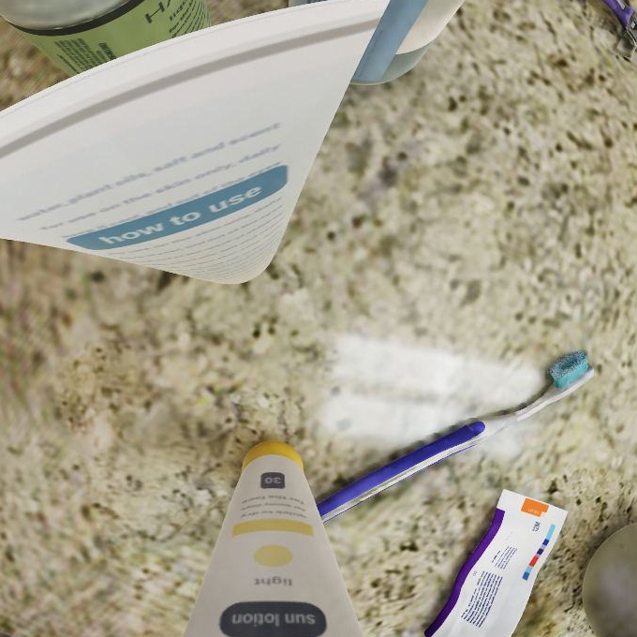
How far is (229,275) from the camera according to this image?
163 millimetres

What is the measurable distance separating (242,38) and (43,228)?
0.04 metres

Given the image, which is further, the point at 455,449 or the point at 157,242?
the point at 455,449

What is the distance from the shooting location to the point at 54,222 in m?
0.07

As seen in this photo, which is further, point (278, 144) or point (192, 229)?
point (192, 229)

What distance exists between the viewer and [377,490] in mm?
237

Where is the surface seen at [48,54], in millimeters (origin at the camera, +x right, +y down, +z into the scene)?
(-93, -98, 143)

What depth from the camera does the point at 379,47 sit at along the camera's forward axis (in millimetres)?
174

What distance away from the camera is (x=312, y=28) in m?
0.04

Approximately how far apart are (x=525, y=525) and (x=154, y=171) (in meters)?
0.28

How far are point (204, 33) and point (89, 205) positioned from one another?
3.6cm

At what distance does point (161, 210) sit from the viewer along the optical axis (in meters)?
0.07

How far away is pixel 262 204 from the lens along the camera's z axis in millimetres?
95

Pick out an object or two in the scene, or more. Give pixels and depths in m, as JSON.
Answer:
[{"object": "toothbrush", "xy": [335, 505], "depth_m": 0.236}]

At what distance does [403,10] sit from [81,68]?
0.11 meters

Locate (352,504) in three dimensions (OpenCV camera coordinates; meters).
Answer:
(0.018, 0.093, 0.237)

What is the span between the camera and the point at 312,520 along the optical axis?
173mm

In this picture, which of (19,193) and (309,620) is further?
(309,620)
